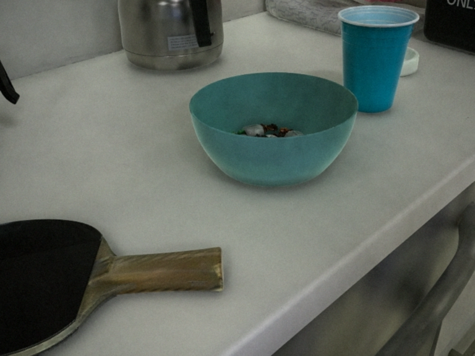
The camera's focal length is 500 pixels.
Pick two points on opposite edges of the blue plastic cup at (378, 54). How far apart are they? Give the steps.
Actual span ≈ 13.7 cm
Edge pixels: (378, 5), (378, 112)
Apparent span = 112 - 5 = 107 px
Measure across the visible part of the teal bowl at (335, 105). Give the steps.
Actual span ≈ 14.9 cm
Edge pixels: (194, 129), (352, 129)
Apparent span = 352 - 194 = 158 px
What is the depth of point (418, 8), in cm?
105.3
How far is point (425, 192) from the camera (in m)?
0.48
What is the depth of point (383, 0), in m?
0.92
